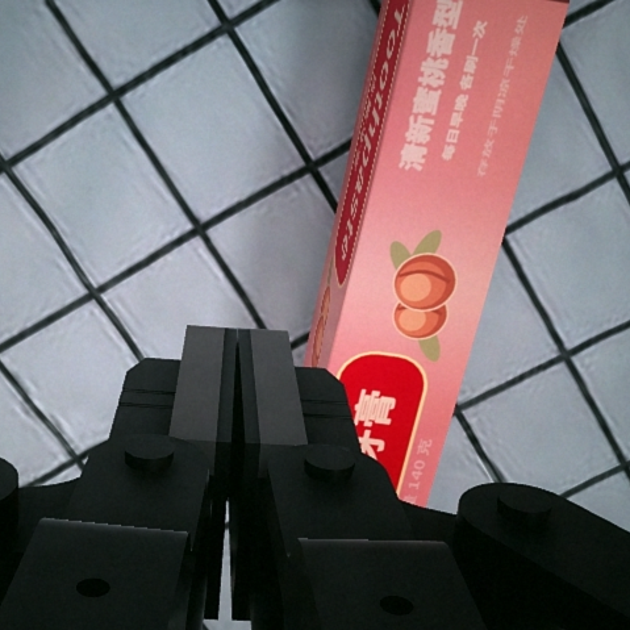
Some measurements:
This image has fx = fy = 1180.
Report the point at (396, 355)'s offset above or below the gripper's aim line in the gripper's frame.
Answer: Down 5.7 cm
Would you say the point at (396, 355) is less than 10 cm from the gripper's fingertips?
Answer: No
